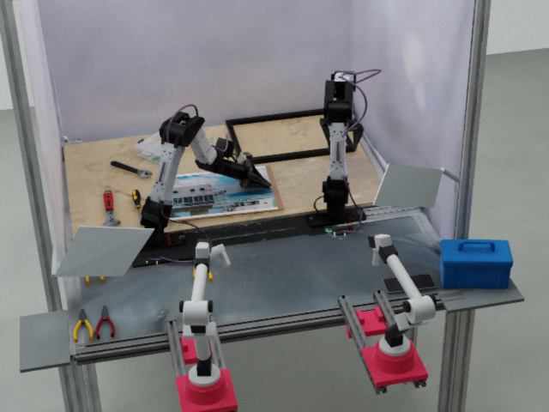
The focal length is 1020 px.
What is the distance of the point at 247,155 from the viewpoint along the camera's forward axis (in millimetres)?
3616

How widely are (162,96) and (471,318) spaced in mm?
1540

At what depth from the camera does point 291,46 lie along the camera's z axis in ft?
12.92

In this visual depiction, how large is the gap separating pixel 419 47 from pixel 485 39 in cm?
44.0

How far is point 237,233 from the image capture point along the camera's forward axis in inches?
132.95

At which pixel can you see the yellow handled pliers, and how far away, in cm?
(82, 313), 301.3 cm

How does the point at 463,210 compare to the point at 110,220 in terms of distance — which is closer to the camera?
the point at 463,210

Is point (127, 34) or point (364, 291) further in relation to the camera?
point (127, 34)

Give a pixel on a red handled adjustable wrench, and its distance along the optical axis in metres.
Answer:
(108, 222), 3.420 metres

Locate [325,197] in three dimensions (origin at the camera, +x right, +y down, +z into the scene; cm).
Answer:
(16.9, -2.7, 336.9)

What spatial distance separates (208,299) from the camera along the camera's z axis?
10.086ft

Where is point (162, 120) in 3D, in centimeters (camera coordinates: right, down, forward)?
(-43.9, -33.5, 398.8)

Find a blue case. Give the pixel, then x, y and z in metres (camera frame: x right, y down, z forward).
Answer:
[490, 269], at (0.643, 0.188, 3.028)

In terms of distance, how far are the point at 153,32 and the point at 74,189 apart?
66.2 centimetres

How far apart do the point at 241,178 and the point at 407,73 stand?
67.5 cm

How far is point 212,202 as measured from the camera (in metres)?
3.52

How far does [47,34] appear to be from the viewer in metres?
3.71

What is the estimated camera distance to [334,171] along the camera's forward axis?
3334 millimetres

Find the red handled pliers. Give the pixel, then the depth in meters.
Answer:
(104, 312), 3.012 meters

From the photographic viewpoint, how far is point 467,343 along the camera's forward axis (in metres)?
3.15

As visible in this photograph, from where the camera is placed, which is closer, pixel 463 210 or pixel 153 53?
pixel 463 210
